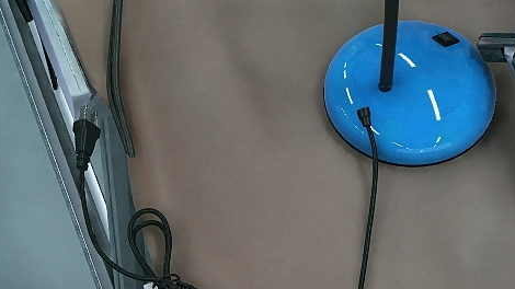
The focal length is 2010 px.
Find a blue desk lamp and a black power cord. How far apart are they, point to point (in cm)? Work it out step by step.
Blue desk lamp: pixel (376, 85), depth ~ 162.0 cm
Black power cord: pixel (84, 128), depth ~ 163.3 cm
Difference across the image ~ 23.7 cm
Depth difference = 163.3 - 162.0 = 1.3 cm
Total distance = sqrt(difference across the image**2 + depth difference**2) = sqrt(23.7**2 + 1.3**2) = 23.7 cm
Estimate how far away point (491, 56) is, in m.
1.634
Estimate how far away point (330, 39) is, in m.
1.699
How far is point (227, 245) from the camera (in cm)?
159.3
